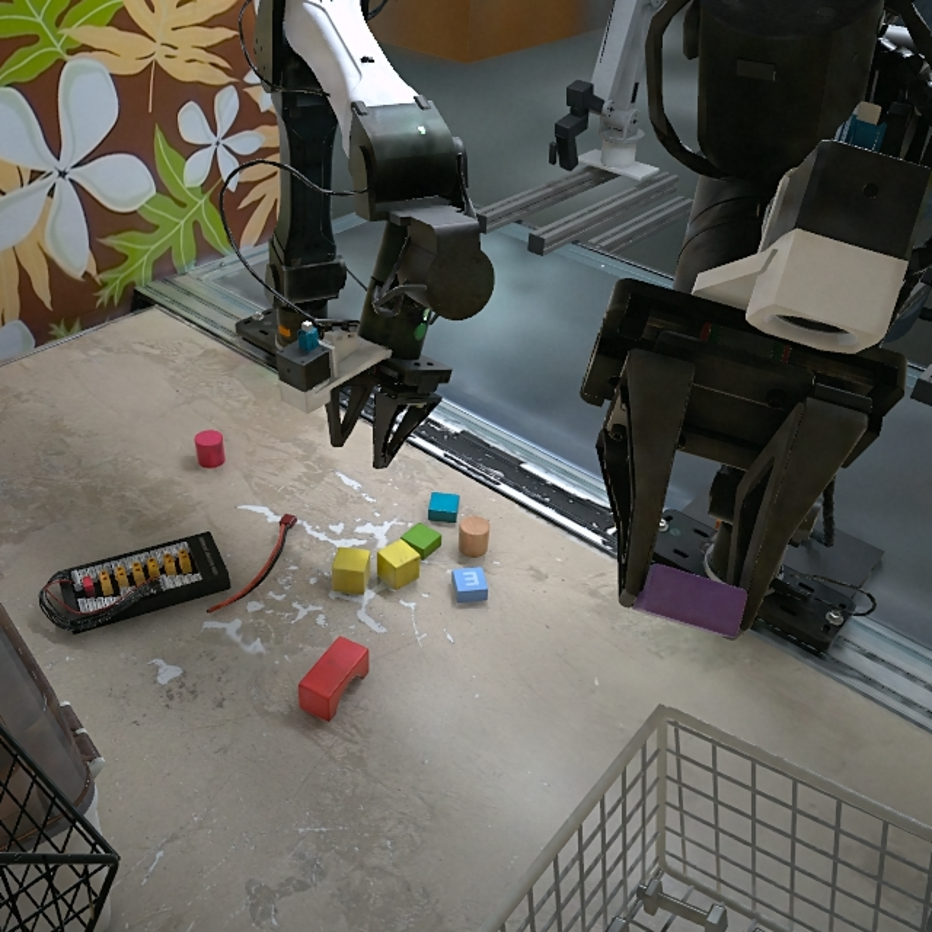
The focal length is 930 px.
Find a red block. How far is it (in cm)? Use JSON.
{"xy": [326, 673], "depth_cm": 74.0}
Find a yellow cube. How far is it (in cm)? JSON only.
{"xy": [401, 567], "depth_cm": 84.5}
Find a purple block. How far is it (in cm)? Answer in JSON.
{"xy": [674, 600], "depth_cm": 28.7}
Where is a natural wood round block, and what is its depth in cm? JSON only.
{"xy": [468, 546], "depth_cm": 89.4}
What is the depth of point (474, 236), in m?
0.678
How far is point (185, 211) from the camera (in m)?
1.312
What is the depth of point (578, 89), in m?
1.469
